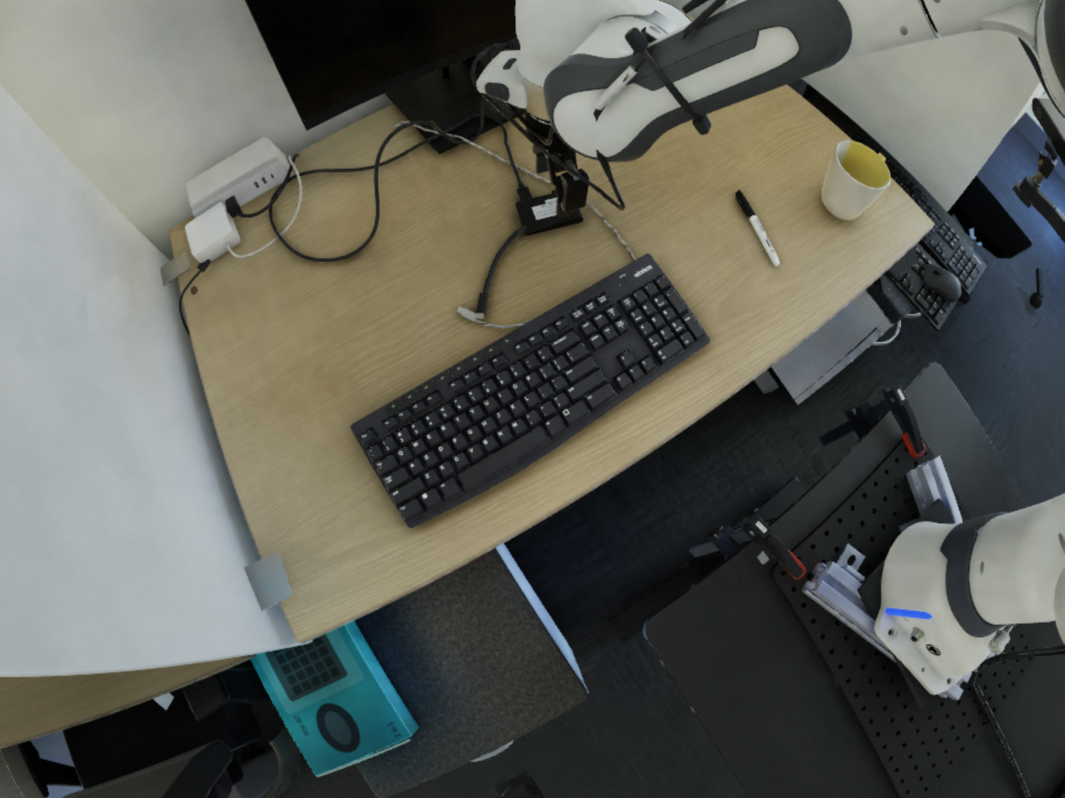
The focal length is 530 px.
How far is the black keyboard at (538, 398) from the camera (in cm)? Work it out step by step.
True span ≈ 14.4 cm
Endpoints: (502, 336), (564, 442)
Apparent span = sqrt((564 - 502)^2 + (442 - 336)^2) = 123 px
Depth = focal length * true span / apparent span = 530 * 14.4 / 123 = 62.0 cm
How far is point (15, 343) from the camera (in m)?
0.362
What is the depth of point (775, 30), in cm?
23.8
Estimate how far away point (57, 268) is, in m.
0.483
